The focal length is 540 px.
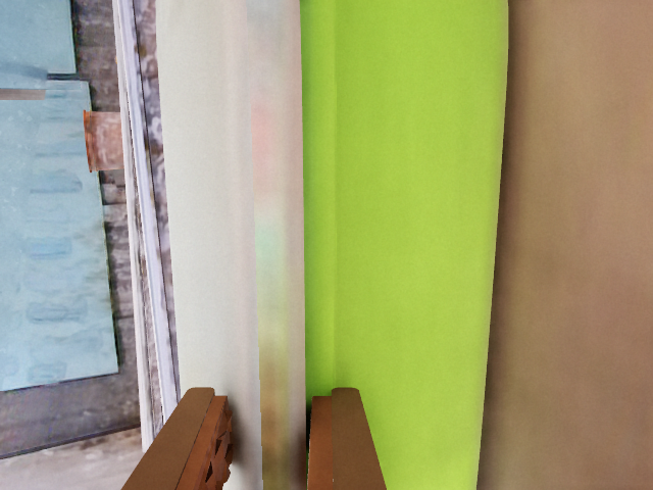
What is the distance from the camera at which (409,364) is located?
0.094 m

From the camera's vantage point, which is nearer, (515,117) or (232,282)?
(232,282)

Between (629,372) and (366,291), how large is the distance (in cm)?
4.1

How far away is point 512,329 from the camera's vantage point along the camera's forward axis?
104 millimetres

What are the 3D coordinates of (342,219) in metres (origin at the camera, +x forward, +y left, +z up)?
(0.081, -0.002, 0.004)

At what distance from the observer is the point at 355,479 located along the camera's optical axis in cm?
6.4

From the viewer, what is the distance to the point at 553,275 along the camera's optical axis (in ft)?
0.304

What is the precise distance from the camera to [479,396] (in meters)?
0.108

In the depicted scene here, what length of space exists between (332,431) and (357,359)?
1.6 centimetres

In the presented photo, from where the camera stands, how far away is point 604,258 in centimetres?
8.3

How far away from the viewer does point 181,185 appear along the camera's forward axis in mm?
114

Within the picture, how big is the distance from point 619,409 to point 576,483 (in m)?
0.018

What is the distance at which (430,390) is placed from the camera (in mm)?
98

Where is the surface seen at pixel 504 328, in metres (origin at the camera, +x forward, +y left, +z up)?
(0.106, -0.035, -0.016)

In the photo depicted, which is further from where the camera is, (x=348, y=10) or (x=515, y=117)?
(x=515, y=117)

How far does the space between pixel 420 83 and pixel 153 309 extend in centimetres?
43.0

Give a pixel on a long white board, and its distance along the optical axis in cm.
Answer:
(156, 273), 46.9 cm
